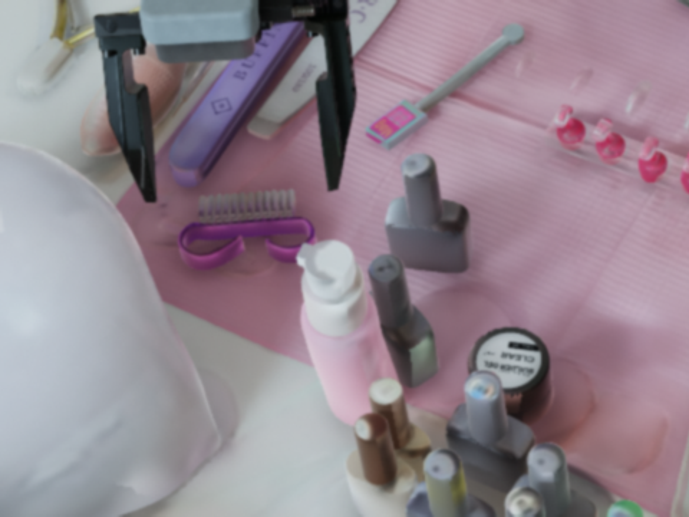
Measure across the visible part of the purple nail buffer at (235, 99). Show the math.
True span ~ 2.2 cm
Edge pixels: (214, 85), (251, 110)
Span in pixels = sqrt((251 - 214)**2 + (110 - 85)**2) = 45 px
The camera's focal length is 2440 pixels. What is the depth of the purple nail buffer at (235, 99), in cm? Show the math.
Distance = focal length * true span / span in pixels = 2440 * 2.2 / 45 = 119.3 cm
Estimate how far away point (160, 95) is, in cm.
118.8
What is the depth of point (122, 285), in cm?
104.8
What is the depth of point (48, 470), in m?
1.043
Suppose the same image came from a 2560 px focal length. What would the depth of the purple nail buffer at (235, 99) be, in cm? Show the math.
Distance = focal length * true span / span in pixels = 2560 * 2.2 / 45 = 125.2 cm
